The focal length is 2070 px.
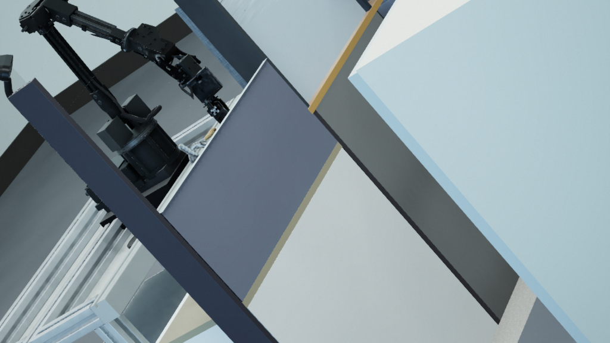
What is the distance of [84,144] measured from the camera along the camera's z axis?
305.3 centimetres

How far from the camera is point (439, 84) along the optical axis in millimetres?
2598

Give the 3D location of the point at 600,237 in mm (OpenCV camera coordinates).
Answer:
(378, 84, 2648)

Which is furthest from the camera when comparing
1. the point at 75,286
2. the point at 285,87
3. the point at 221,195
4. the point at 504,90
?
the point at 75,286

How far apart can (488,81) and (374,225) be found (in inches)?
36.00

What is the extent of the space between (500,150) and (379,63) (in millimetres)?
190

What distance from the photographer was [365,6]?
146.08 inches

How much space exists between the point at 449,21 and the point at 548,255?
362 millimetres

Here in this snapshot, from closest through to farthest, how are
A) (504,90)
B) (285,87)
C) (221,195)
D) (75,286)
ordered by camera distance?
(504,90) < (221,195) < (285,87) < (75,286)

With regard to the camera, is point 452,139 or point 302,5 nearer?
point 452,139

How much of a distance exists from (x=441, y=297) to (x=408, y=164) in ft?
0.822

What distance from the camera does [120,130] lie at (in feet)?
12.442

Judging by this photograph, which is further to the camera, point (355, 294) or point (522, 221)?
point (355, 294)

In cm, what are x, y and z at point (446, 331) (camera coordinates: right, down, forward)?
(23.8, 27.0, 347.4)

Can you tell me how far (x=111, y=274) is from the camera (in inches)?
146.88

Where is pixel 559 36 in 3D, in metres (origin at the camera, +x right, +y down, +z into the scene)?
(0.308, -0.163, 2.496)

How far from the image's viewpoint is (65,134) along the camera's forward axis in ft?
10.024

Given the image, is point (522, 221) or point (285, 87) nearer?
point (522, 221)

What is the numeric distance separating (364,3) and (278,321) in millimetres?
762

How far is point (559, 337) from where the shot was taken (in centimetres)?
337.5

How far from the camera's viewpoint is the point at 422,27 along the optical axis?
2.569 meters

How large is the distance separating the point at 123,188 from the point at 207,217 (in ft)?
0.517

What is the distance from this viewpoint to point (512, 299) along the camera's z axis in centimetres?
363.6
